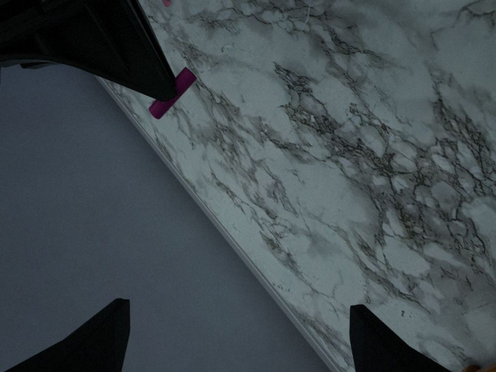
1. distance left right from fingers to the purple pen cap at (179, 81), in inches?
The horizontal offset in the image from the tool tip to the purple pen cap at (179, 81) is 1.9 in left.
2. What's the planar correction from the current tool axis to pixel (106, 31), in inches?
The sideways and vertical offset from the gripper's axis to pixel (106, 31) is 3.7 in left and 5.9 in up.
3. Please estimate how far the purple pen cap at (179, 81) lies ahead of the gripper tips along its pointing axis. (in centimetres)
Projected onto the approach axis, the distance from the fingertips to the purple pen cap at (179, 81) comes to 14.5 cm.
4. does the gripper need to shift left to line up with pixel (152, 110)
yes
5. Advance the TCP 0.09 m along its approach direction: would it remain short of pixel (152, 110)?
yes
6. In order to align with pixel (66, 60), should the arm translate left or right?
Relative to my fingers, pixel (66, 60) is on my left.
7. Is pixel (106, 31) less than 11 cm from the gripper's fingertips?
no
